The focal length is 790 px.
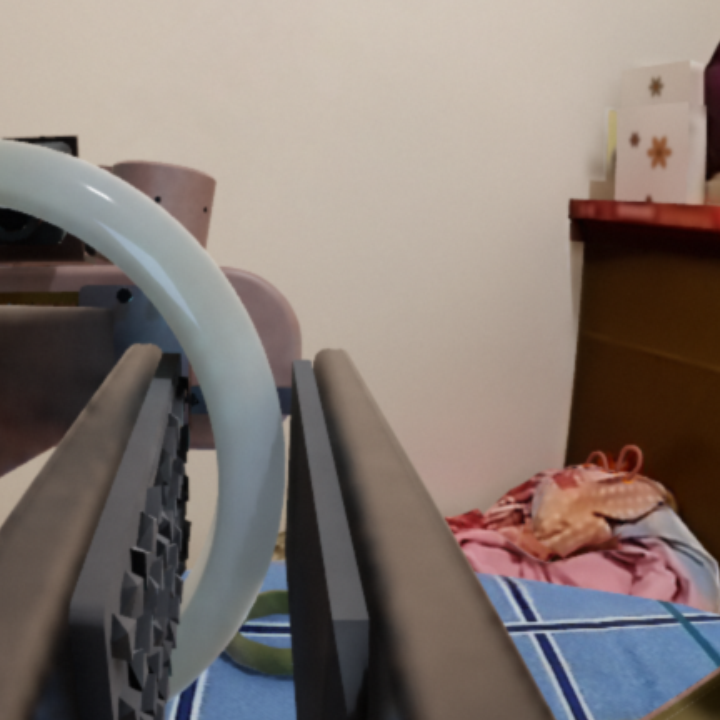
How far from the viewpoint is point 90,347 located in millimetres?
163

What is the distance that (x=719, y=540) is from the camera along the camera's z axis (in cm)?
120.2

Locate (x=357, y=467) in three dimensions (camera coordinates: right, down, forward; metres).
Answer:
(0.000, 0.008, 0.058)

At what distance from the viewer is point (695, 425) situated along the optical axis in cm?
125.7

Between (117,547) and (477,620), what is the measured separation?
0.022m

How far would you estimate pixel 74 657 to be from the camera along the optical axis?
4.0cm

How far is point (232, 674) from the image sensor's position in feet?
1.050

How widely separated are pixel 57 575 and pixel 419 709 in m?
0.021

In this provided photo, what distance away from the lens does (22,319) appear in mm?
118

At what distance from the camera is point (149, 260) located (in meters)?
0.074

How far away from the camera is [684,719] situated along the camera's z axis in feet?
0.786

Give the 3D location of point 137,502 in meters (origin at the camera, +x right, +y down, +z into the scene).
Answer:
(-0.015, 0.010, 0.053)

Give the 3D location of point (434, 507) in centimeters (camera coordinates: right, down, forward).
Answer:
(0.5, 1.0, 5.3)

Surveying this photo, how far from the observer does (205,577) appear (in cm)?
7.9
